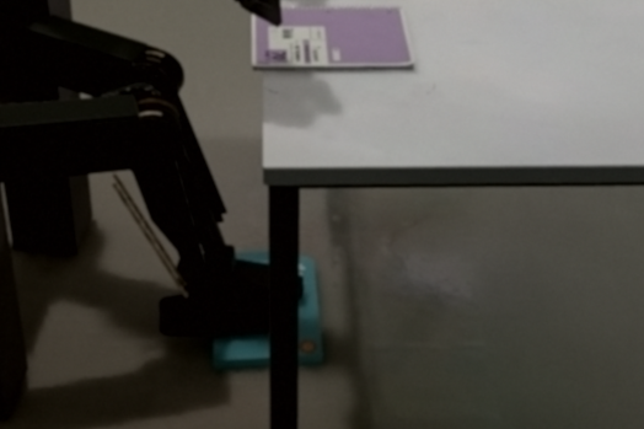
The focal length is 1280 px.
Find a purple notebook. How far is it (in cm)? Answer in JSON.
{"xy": [337, 42], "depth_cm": 211.3}
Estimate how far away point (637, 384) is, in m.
2.557
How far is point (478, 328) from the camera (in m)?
2.668
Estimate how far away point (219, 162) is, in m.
3.118
